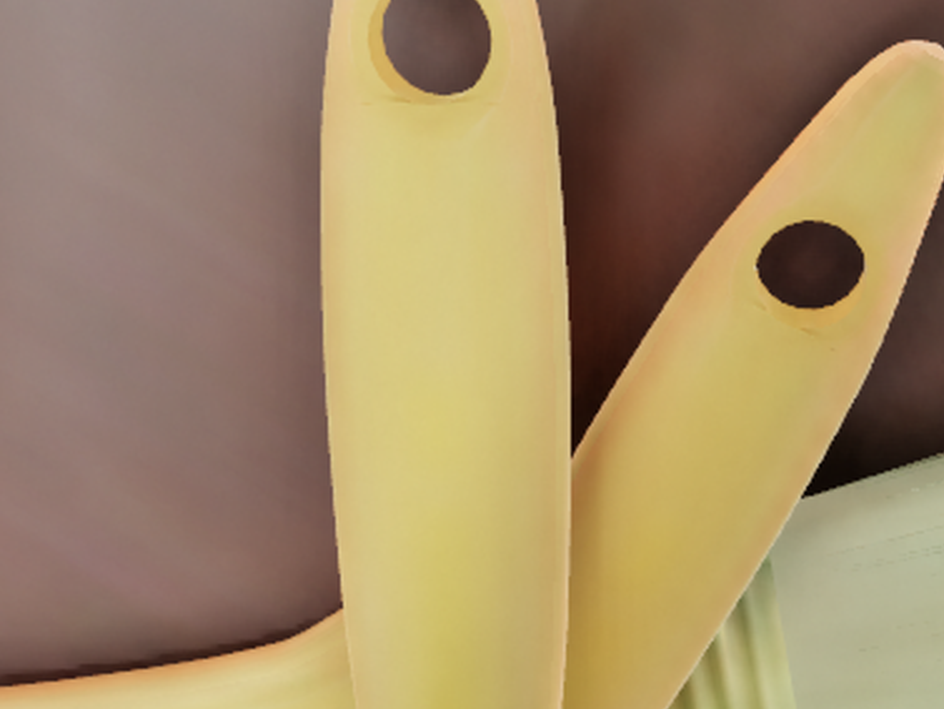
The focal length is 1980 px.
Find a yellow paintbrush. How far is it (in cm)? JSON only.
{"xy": [482, 467], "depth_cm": 12.8}
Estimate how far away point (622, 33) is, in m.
0.150
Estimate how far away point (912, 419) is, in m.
0.162
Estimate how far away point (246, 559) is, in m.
0.165
